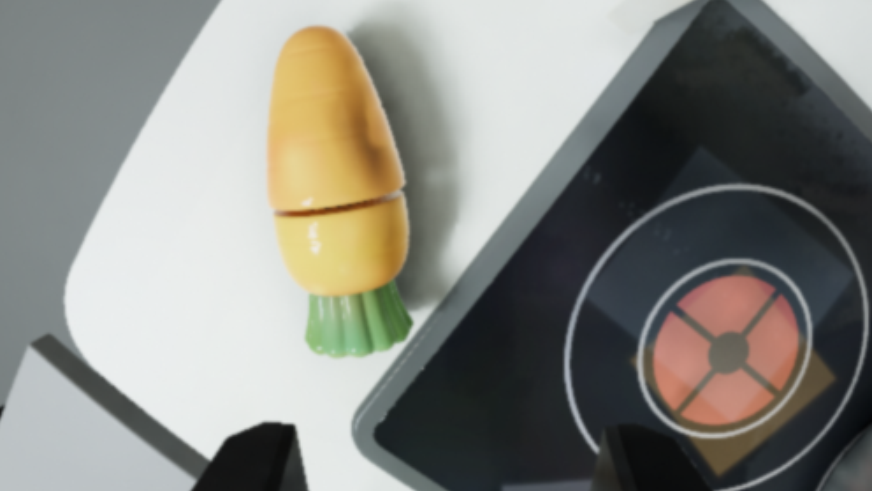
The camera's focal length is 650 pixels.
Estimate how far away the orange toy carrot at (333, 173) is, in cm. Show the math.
Physical size ≈ 8.6 cm
Opposite edges: (320, 24), (350, 355)
Size in the image = √((350 - 320)² + (355 - 24)²) = 332 px
Distance = focal length × physical size / size in the image = 650 × 8.6 / 332 = 16.8 cm
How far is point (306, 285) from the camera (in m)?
0.167
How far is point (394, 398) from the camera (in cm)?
20.2
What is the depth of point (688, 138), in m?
0.181
